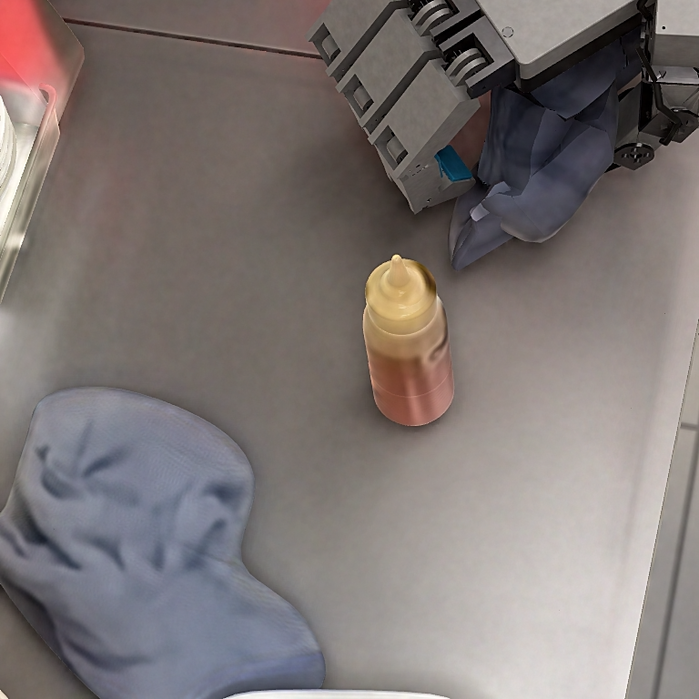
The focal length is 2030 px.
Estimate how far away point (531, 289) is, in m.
1.084
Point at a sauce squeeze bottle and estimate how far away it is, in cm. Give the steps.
Location: (405, 379)
Edges: (369, 368), (451, 358)
Size in pixels = sqrt((451 - 369)**2 + (368 - 358)**2) = 83 px
Physical size ~ 4.1 cm
Distance = focal length * physical size / size in pixels = 2030 * 4.1 / 83 = 100.3 cm
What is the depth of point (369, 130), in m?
1.027
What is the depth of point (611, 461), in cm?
103.2
